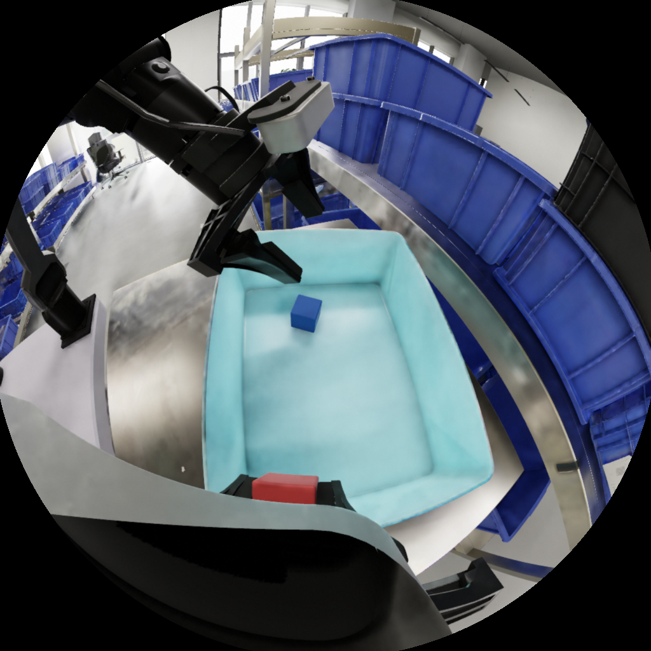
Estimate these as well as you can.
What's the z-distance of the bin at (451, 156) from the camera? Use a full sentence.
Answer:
The depth of the bin at (451, 156) is 264 mm.
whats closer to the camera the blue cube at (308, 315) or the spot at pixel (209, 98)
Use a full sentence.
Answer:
Out of the blue cube at (308, 315) and the spot at pixel (209, 98), closest to the camera is the spot at pixel (209, 98).
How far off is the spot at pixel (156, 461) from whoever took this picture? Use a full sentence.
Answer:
In camera coordinates, the spot at pixel (156, 461) has a depth of 198 mm.
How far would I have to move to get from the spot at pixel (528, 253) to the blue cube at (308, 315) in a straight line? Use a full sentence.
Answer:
The distance from the spot at pixel (528, 253) to the blue cube at (308, 315) is 326 mm.
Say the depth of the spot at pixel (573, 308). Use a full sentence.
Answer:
The distance between the lens and the spot at pixel (573, 308) is 175 mm.
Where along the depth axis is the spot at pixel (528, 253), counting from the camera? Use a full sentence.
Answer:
The z-distance from the camera to the spot at pixel (528, 253) is 223 mm.
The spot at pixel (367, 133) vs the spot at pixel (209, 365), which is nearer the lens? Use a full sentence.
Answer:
Of the spot at pixel (367, 133) and the spot at pixel (209, 365), the one in front from the camera's view is the spot at pixel (209, 365).
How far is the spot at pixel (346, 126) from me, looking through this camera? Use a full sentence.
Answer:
Seen from the camera, the spot at pixel (346, 126) lies at a depth of 429 mm.
